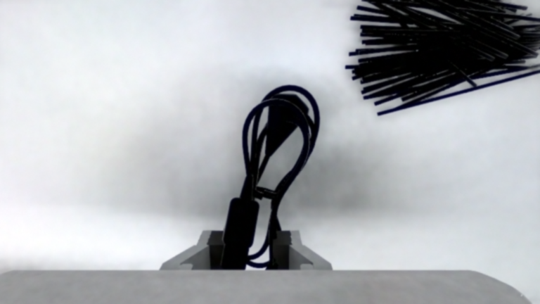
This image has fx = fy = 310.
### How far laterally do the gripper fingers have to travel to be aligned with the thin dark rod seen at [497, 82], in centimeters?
Roughly 13.9 centimeters right.

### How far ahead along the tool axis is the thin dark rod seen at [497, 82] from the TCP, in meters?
Close to 0.025 meters.

